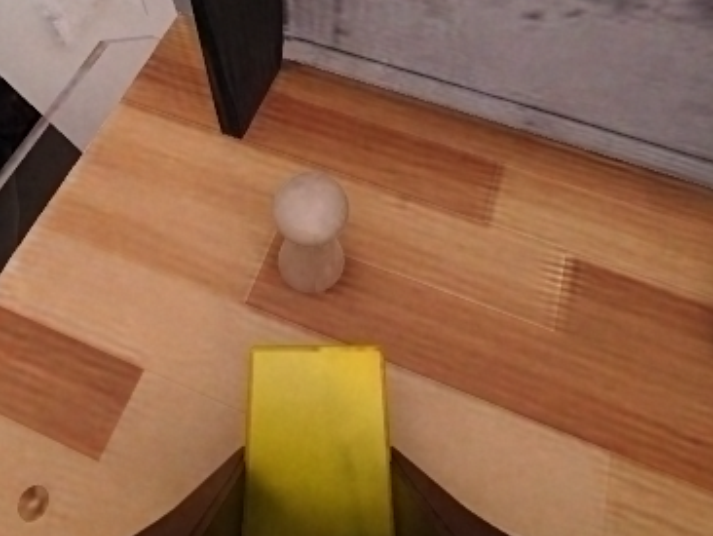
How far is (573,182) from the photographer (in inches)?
7.24

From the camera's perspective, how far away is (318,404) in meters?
0.097

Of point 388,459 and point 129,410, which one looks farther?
point 129,410

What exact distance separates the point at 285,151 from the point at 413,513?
0.135 meters

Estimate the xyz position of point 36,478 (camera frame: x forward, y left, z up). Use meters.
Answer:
(0.140, 0.099, -0.063)

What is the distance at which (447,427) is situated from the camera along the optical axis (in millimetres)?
157

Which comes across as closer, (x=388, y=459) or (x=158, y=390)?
(x=388, y=459)

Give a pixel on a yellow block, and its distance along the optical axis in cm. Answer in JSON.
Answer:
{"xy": [339, 494], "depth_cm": 9.4}

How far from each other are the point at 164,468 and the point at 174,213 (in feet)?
0.277

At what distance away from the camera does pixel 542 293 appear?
17.1cm

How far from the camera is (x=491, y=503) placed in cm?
15.3

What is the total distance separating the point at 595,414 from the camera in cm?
16.3

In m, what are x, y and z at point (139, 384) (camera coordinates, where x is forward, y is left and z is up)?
(0.149, 0.073, -0.037)

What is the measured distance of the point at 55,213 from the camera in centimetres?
15.9

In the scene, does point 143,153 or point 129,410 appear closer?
point 129,410

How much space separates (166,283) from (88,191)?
0.051 m

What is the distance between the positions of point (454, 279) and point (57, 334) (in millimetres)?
140

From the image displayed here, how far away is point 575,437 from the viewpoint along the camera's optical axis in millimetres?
160
